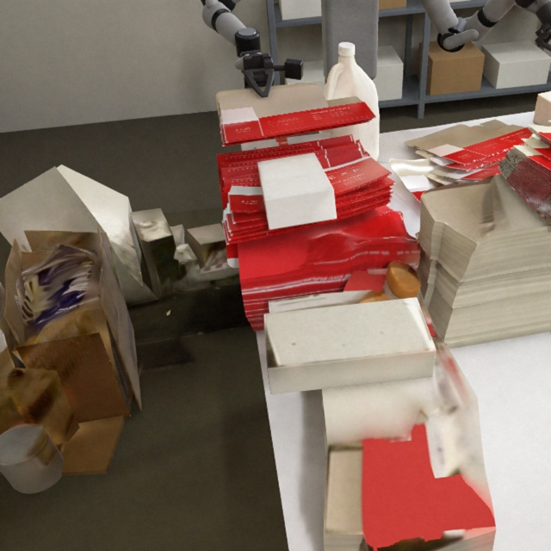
(1) Distance between the white block at (x=289, y=342) and the spot at (x=257, y=107) please
(A) 0.67 meters
(B) 1.22 meters
Solution: A
(2) Given 2.5 meters, is the flat red carton at (x=343, y=179) nearer the camera than that?
(A) No
(B) Yes
Solution: B
(3) Work out how far the spot at (x=257, y=107) is from the camera's viewpoint.
(A) 2.56 meters
(B) 1.30 meters
(C) 5.04 meters
(D) 0.66 meters
Solution: B
(4) What depth does the camera see the spot at (x=95, y=510) at?
(A) 1.23 meters
(B) 1.84 meters
Solution: B
(5) So which is further, the white block at (x=289, y=342) or the cardboard waste box at (x=48, y=309)?
(A) the cardboard waste box
(B) the white block
Solution: A
